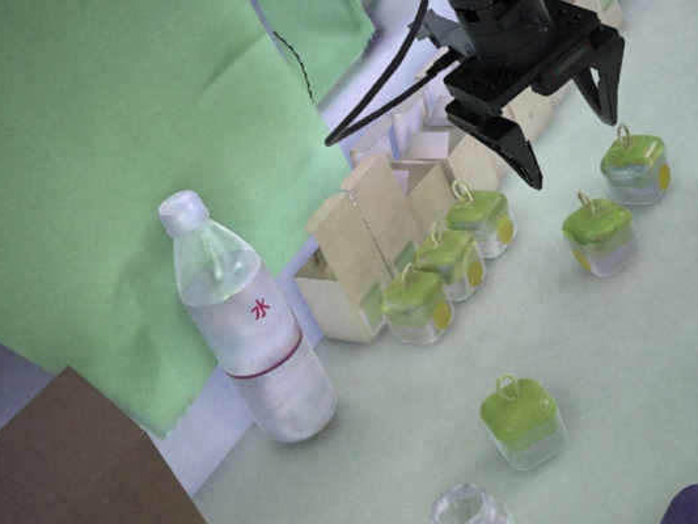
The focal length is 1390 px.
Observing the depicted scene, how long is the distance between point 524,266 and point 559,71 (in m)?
0.209

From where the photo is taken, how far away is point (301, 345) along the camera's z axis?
3.340ft

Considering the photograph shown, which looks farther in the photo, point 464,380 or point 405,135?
point 405,135

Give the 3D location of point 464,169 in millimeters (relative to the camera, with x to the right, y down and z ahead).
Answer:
(98, -78, 1179)

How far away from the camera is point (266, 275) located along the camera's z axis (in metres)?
0.989

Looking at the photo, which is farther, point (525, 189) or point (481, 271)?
point (525, 189)

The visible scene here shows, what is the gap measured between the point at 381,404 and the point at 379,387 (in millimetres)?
21

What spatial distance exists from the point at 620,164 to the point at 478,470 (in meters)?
0.293

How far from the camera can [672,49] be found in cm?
128.7

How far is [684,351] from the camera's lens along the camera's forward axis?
956 mm

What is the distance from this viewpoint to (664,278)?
3.371 ft

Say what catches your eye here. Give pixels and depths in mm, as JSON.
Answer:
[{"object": "tall water bottle", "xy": [237, 337], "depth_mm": 984}, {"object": "small beige box", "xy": [343, 311], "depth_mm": 1101}]

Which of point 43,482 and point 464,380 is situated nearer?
point 43,482

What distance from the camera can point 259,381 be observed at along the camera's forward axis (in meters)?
1.007

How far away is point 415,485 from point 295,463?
0.368 feet

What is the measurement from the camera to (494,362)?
1031 millimetres

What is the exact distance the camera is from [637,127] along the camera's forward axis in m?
1.205

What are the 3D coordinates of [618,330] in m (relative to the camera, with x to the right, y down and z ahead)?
(0.195, 0.050, 1.002)
